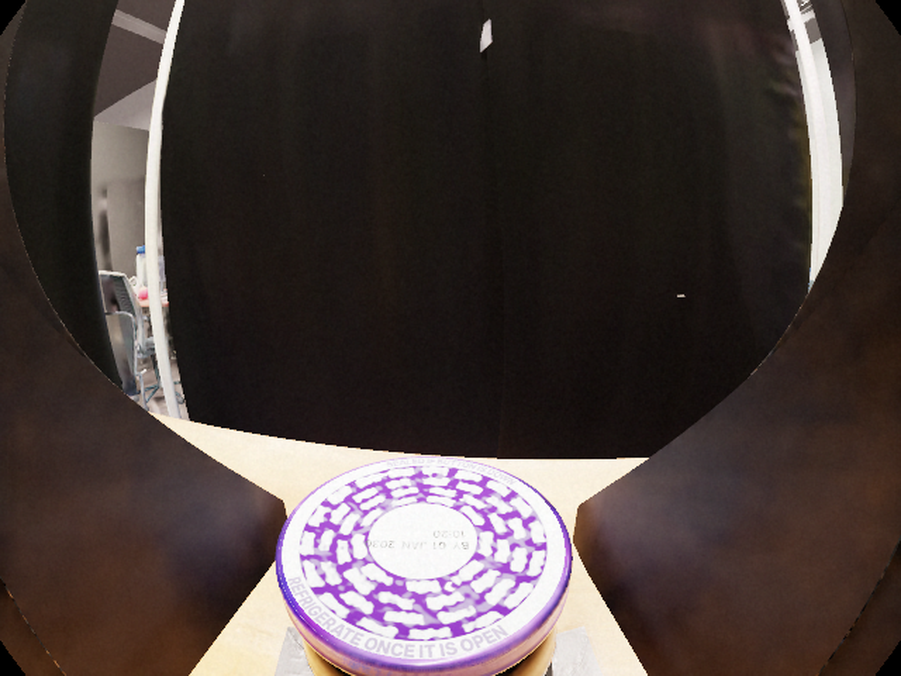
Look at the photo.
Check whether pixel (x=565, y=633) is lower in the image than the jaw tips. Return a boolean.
True.
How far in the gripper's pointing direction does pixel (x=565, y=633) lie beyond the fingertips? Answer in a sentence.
Looking down the gripper's axis, the fingertips are behind pixel (x=565, y=633) by 0.059 m.
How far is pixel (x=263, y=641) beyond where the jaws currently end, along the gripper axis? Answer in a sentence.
The approach depth from the fingertips to pixel (x=263, y=641) is about 0.044 m.
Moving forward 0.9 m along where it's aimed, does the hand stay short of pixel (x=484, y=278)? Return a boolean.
false
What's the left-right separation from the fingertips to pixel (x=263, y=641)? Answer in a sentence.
With respect to the gripper tips, the lateral displacement of pixel (x=263, y=641) is 0.096 m to the left.
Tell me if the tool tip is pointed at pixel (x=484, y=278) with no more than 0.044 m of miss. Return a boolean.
false
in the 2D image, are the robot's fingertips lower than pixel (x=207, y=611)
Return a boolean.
False.
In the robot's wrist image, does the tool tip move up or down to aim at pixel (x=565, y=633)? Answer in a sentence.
In the camera picture, the vertical way to aim at pixel (x=565, y=633) is down.
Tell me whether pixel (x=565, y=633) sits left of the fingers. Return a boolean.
false
